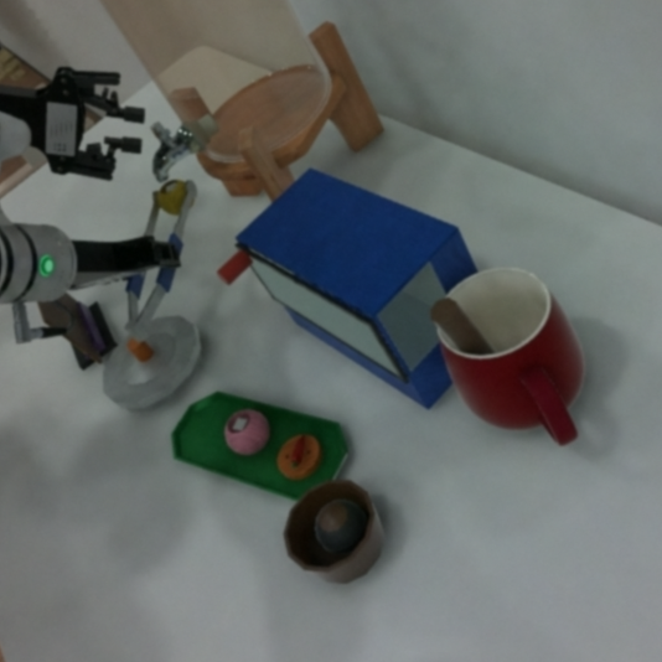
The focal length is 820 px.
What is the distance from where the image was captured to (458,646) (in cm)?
50.9

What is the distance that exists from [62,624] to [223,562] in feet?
0.47

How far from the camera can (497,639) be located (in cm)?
50.2

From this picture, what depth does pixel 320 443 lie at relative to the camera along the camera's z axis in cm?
64.8

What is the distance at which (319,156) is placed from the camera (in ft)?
3.00

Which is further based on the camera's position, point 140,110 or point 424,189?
point 424,189

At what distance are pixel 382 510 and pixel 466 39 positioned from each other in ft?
1.29

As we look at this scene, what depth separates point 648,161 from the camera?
60.8 centimetres

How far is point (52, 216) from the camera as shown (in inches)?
43.22

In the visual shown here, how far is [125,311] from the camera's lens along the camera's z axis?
88.3 cm

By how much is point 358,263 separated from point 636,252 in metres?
0.23

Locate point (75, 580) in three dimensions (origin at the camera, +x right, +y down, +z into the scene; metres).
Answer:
(-0.206, 0.200, 0.673)

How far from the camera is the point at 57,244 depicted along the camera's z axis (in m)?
0.59

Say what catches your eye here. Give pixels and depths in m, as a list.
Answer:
- red cup [551,375]: 0.536 m
- holder [92,324]: 0.868 m
- case [324,277]: 0.595 m
- clear water dispenser jar [259,72]: 0.706 m

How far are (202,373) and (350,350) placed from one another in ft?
0.55

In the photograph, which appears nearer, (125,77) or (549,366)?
(549,366)

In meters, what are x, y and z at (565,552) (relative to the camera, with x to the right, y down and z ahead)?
(0.146, 0.137, 0.516)

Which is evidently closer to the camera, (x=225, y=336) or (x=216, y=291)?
(x=225, y=336)
